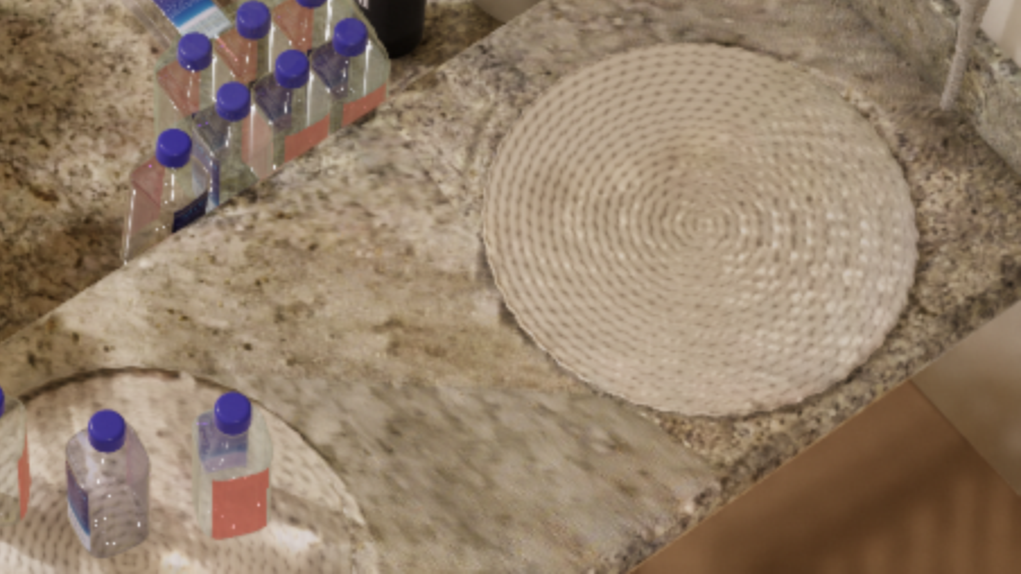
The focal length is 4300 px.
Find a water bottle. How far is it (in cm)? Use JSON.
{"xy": [96, 475], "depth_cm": 346.6}
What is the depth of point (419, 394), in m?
3.676
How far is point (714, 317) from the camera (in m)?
3.718
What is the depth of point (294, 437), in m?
3.646
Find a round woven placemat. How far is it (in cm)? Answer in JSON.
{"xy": [699, 168], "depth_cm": 380.0}
